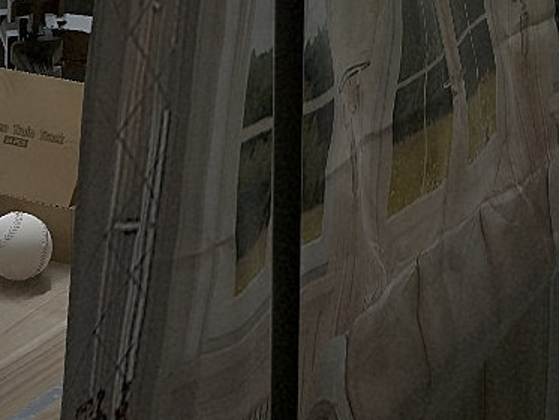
**Question:** From the camera's point of view, which is nearer: the white ball @ 12,234 or the spot at pixel 114,111? Use a full sentence.
**Answer:** Of the two, the white ball @ 12,234 and the spot at pixel 114,111, the one nearest the camera is the spot at pixel 114,111.

**Question:** From the camera's point of view, which is nearer: the spot at pixel 538,27 or the spot at pixel 337,149? Use a full sentence.
**Answer:** Of the two, the spot at pixel 538,27 and the spot at pixel 337,149, the one nearest the camera is the spot at pixel 337,149.

**Question:** From the camera's point of view, which is nearer: the spot at pixel 221,174 or the spot at pixel 544,15? Use a full sentence.
**Answer:** Of the two, the spot at pixel 221,174 and the spot at pixel 544,15, the one nearest the camera is the spot at pixel 221,174.

**Question:** From the viewpoint of this shot, is the spot at pixel 531,120 under 3 meters away?
**Answer:** Yes.

**Question:** Give me the depth of the spot at pixel 445,411. Answer in m. Use a full sentence.
**Answer:** The photo places the spot at pixel 445,411 at a depth of 2.07 meters.

**Question:** How far is the white ball @ 12,234 to the spot at pixel 337,149 in m? Use a full sentence.
**Answer:** Taking depth into account, the white ball @ 12,234 and the spot at pixel 337,149 are 0.57 meters apart.

